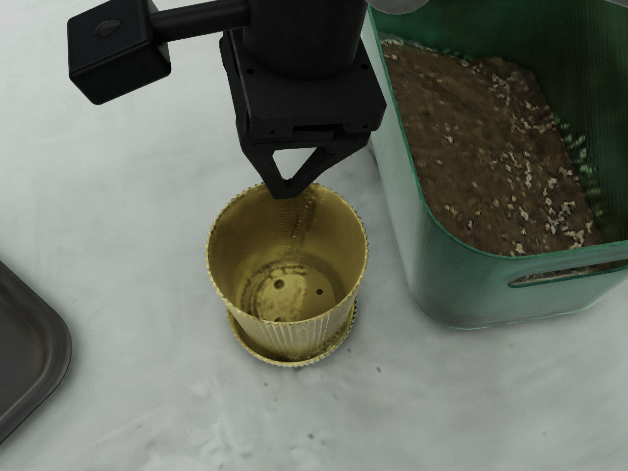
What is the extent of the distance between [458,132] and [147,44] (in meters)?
0.238

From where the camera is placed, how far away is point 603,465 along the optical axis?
1.408ft

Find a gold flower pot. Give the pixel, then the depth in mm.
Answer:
(289, 267), 485 mm

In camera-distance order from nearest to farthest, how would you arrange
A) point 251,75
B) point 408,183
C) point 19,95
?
1. point 251,75
2. point 408,183
3. point 19,95

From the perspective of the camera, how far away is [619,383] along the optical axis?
1.485ft

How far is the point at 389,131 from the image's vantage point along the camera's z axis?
42.0 cm

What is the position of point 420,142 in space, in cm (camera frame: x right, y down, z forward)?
(6.8, -5.9, 42.5)

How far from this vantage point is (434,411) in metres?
0.447

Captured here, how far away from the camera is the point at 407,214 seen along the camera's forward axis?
0.414 meters

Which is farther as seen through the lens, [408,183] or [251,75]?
[408,183]

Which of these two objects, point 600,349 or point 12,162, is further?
point 12,162

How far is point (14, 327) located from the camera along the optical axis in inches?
18.70

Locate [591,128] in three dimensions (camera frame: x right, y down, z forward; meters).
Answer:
(0.201, -0.077, 0.483)

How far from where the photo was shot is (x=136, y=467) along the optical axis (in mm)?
434

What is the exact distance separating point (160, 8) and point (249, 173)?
202 millimetres

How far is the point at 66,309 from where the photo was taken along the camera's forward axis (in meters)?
0.484

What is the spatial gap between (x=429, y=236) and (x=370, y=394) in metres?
0.140

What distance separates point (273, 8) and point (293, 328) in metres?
0.178
